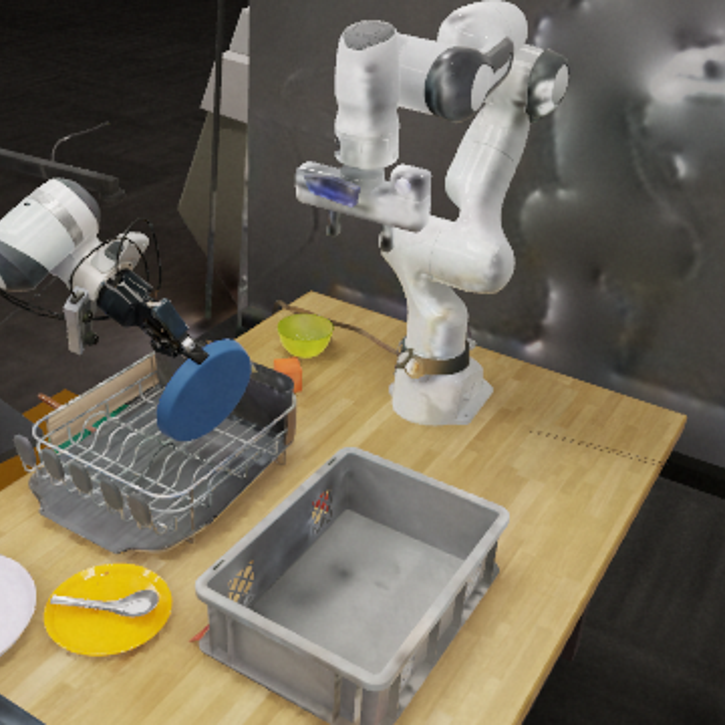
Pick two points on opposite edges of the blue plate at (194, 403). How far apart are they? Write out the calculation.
Physical span ≈ 17.7 cm
Opposite edges: (162, 432), (244, 350)
Span in pixels = √((244 - 162)² + (432 - 350)²) = 116 px
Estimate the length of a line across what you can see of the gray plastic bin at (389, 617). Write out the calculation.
Physical span ≈ 40.2 cm
Opposite edges: (269, 690), (419, 473)
Span in pixels = √((419 - 269)² + (690 - 473)²) = 264 px
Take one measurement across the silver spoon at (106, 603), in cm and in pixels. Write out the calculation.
Physical span ≈ 14.7 cm
Opposite edges: (50, 603), (156, 603)
Span in pixels = 156 - 50 = 106 px
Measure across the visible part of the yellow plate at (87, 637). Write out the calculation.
Physical span ≈ 17.8 cm
Opposite edges: (44, 610), (171, 610)
Span in pixels = 171 - 44 = 127 px
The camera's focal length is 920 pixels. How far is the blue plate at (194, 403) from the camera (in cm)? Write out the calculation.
Distance from the camera = focal length · physical span / span in pixels = 920 · 17.7 / 116 = 140.4 cm
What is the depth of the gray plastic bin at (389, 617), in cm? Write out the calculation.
Distance from the camera = focal length · physical span / span in pixels = 920 · 40.2 / 264 = 140.1 cm
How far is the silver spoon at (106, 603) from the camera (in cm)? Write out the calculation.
Distance from the camera = focal length · physical span / span in pixels = 920 · 14.7 / 106 = 127.6 cm
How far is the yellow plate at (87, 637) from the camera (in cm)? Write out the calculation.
Distance from the camera = focal length · physical span / span in pixels = 920 · 17.8 / 127 = 128.9 cm
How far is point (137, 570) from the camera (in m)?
1.39
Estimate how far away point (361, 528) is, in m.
1.51
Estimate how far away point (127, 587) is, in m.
1.37
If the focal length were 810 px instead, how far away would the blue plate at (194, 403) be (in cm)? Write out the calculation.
Distance from the camera = focal length · physical span / span in pixels = 810 · 17.7 / 116 = 123.6 cm
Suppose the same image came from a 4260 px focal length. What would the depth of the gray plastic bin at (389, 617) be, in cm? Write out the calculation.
Distance from the camera = focal length · physical span / span in pixels = 4260 · 40.2 / 264 = 648.7 cm
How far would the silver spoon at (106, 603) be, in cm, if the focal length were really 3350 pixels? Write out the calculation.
Distance from the camera = focal length · physical span / span in pixels = 3350 · 14.7 / 106 = 464.6 cm
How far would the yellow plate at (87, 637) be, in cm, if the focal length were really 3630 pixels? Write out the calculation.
Distance from the camera = focal length · physical span / span in pixels = 3630 · 17.8 / 127 = 508.8 cm
